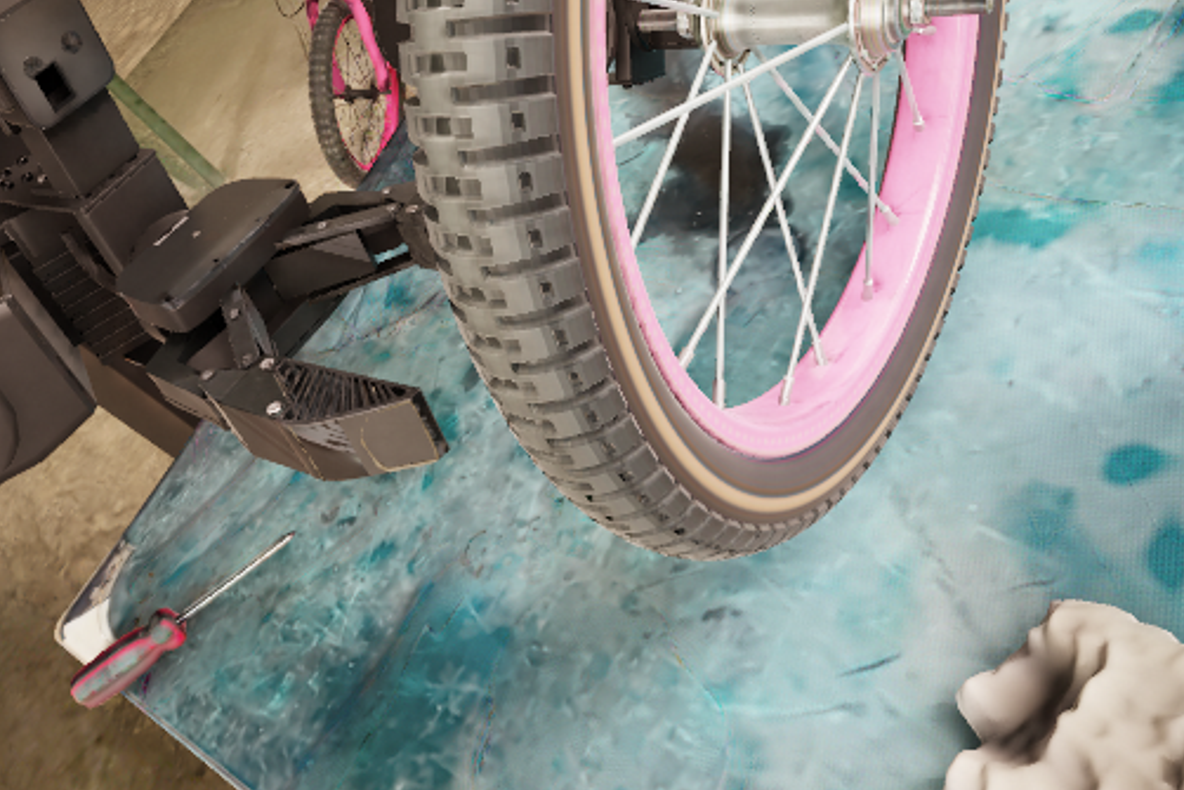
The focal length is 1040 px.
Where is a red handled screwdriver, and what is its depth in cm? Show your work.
Position in the image: (114, 659)
Edge pixels: (75, 698), (294, 533)
Apparent size = √((294 − 75)² + (698 − 533)²) = 274 px
Real size ≈ 17.1 cm
Distance from the camera = focal length × real size / apparent size = 1040 × 17.1 / 274 = 64.9 cm
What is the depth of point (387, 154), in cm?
87.3
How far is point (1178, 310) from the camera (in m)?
0.441
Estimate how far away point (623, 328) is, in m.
0.271
